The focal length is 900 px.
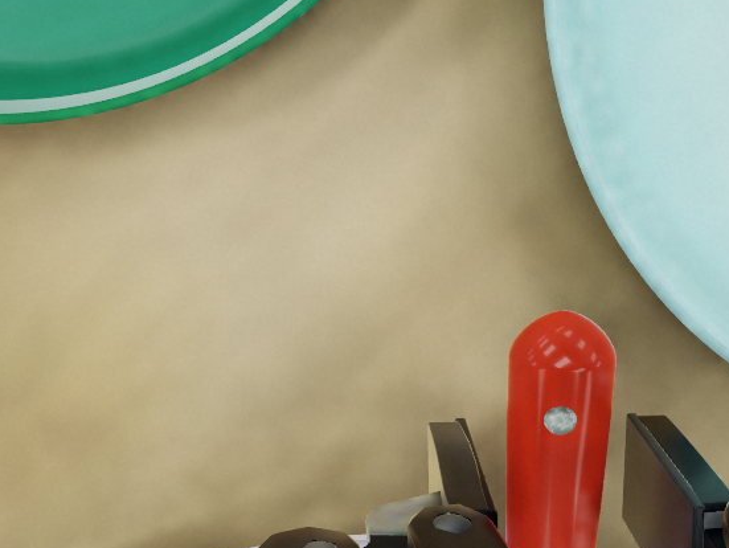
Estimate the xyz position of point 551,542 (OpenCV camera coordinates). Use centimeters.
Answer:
(3.3, 4.7, 15.7)

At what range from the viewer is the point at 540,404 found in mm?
148

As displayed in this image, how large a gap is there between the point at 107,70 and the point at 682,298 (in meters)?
0.12

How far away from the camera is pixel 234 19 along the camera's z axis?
6.79 inches

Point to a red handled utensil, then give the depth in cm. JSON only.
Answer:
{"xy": [572, 383], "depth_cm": 14.6}

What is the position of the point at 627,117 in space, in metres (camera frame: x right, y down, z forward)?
(0.052, -0.031, 0.179)

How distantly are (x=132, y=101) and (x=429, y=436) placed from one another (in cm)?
7.9

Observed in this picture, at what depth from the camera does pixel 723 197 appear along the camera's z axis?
18.3 centimetres

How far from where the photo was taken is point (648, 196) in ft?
0.60

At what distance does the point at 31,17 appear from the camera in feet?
0.57

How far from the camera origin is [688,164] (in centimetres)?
18.1

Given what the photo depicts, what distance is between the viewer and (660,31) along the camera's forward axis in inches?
6.91

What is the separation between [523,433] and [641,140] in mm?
66

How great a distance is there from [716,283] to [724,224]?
0.040ft

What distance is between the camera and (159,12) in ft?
0.57
